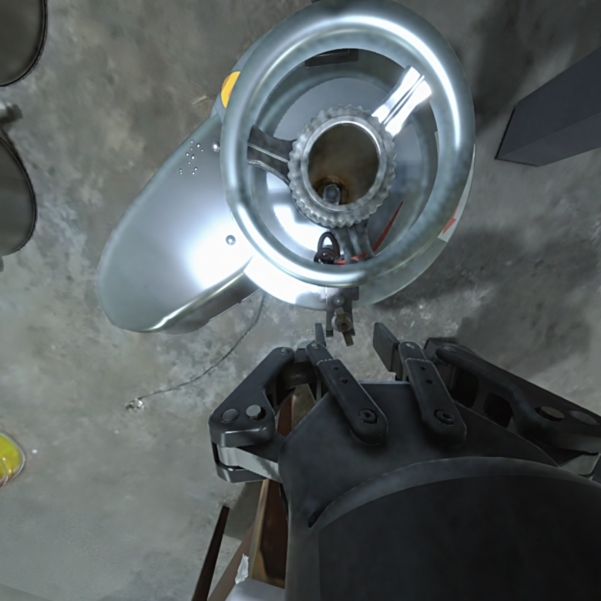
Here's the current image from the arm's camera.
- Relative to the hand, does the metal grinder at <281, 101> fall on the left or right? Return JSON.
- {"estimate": "left"}
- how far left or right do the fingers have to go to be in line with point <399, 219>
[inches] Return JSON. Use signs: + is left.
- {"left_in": -1.7}
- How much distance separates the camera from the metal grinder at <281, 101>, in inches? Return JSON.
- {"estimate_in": 5.9}
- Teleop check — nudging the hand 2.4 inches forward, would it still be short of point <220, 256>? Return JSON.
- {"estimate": false}
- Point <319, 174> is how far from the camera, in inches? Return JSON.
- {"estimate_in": 8.0}
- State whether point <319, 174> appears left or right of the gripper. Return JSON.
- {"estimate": "left"}
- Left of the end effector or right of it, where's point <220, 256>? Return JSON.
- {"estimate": "left"}
